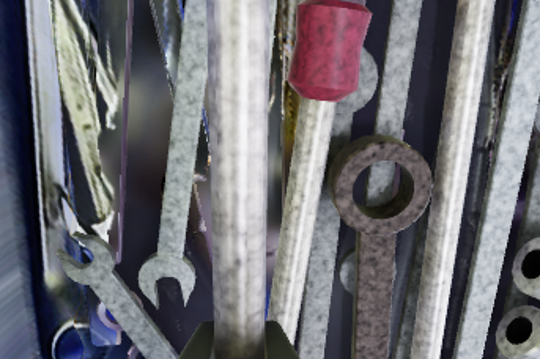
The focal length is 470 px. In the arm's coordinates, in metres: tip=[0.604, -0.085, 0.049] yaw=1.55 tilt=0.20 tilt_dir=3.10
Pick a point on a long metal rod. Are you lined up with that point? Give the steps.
Long metal rod: pixel (457, 144)
Where the gripper would land: (240, 208)
Error right in the image ≈ 0.079 m
Error up in the image ≈ 0.029 m
Image right, in the arm's axes = (cos(yaw), sin(yaw)) = (cos(1.55), sin(1.55)) = (0.021, 1.000)
Image up, in the arm's axes = (-sin(yaw), cos(yaw)) = (-1.000, 0.021)
Move = error right × image right + error up × image up = 0.079 × (0.021, 1.000) + 0.029 × (-1.000, 0.021) = (-0.027, 0.080) m
Target = tip + move = (0.604, -0.085) + (-0.027, 0.080) = (0.577, -0.005) m
Length of the move = √((-0.027)² + 0.080²) = 0.084 m
Lined up (within 0.02 m)? 0.084 ≥ 0.02, so no
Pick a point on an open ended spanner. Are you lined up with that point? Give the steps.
Open ended spanner: pixel (90, 274)
Where the gripper would land: (240, 208)
Error right in the image ≈ -0.062 m
Error up in the image ≈ -0.029 m
Image right, in the arm's axes = (cos(yaw), sin(yaw)) = (cos(1.55), sin(1.55)) = (0.021, 1.000)
Image up, in the arm's axes = (-sin(yaw), cos(yaw)) = (-1.000, 0.021)
Move = error right × image right + error up × image up = -0.062 × (0.021, 1.000) + (-0.029) × (-1.000, 0.021) = (0.028, -0.063) m
Target = tip + move = (0.604, -0.085) + (0.028, -0.063) = (0.632, -0.148) m
Length of the move = √(0.028² + (-0.063)²) = 0.069 m
Lined up (within 0.02 m)? 0.069 ≥ 0.02, so no
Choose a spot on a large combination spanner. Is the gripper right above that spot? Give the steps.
Large combination spanner: pixel (507, 178)
Where the gripper would land: (240, 208)
Error right in the image ≈ 0.106 m
Error up in the image ≈ 0.013 m
Image right, in the arm's axes = (cos(yaw), sin(yaw)) = (cos(1.55), sin(1.55)) = (0.021, 1.000)
Image up, in the arm's axes = (-sin(yaw), cos(yaw)) = (-1.000, 0.021)
Move = error right × image right + error up × image up = 0.106 × (0.021, 1.000) + 0.013 × (-1.000, 0.021) = (-0.011, 0.106) m
Target = tip + move = (0.604, -0.085) + (-0.011, 0.106) = (0.593, 0.021) m
Length of the move = √((-0.011)² + 0.106²) = 0.107 m
Lined up (within 0.02 m)? 0.107 ≥ 0.02, so no
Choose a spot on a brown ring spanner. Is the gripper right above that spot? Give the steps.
Brown ring spanner: pixel (377, 292)
Where the gripper would land: (240, 208)
Error right in the image ≈ 0.057 m
Error up in the image ≈ -0.035 m
Image right, in the arm's axes = (cos(yaw), sin(yaw)) = (cos(1.55), sin(1.55)) = (0.021, 1.000)
Image up, in the arm's axes = (-sin(yaw), cos(yaw)) = (-1.000, 0.021)
Move = error right × image right + error up × image up = 0.057 × (0.021, 1.000) + (-0.035) × (-1.000, 0.021) = (0.036, 0.056) m
Target = tip + move = (0.604, -0.085) + (0.036, 0.056) = (0.640, -0.029) m
Length of the move = √(0.036² + 0.056²) = 0.067 m
Lined up (within 0.02 m)? 0.067 ≥ 0.02, so no
